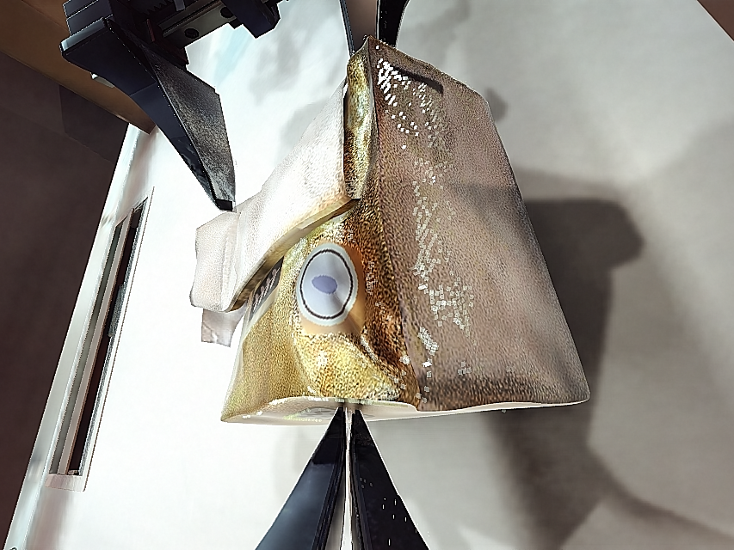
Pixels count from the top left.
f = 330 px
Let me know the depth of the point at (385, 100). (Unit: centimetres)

about 8.5 cm

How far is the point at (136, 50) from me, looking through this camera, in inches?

about 5.1 in

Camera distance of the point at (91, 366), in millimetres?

about 416 mm

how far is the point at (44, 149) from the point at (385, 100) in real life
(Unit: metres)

about 0.696 m

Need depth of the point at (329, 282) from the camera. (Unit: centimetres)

about 7.9 cm

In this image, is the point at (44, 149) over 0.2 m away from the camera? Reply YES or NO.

YES

